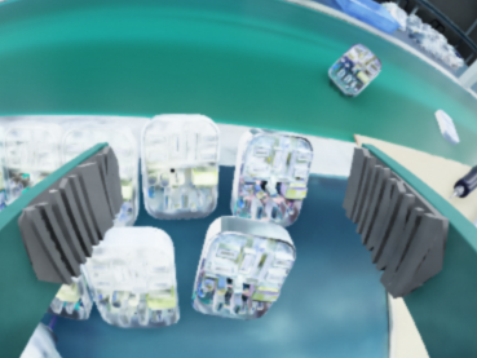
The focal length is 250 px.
What's the camera depth reading for the spot at [0, 200]? Say it as you would aloud. -> six inches
Would moving the gripper 20 inches in its pointing direction leave it still before the spot at [153, 45]? -> no
pointing line of jaws within 1 inch of the spot at [256, 234] -> no
To point directly at the spot at [153, 45], which way does the arm need to shift in the wrist camera view, upward or downward? -> up
The spot at [0, 200] relative to the end effector axis, up/down, as seen from the wrist camera? Say it as you would aloud. -> two inches down
am i left of the spot at [153, 45] -> no
What distance separates the spot at [256, 234] from the camera? Say it as you would aloud. -> six inches
I'm aiming for the spot at [0, 200]: left or right from here? -> left
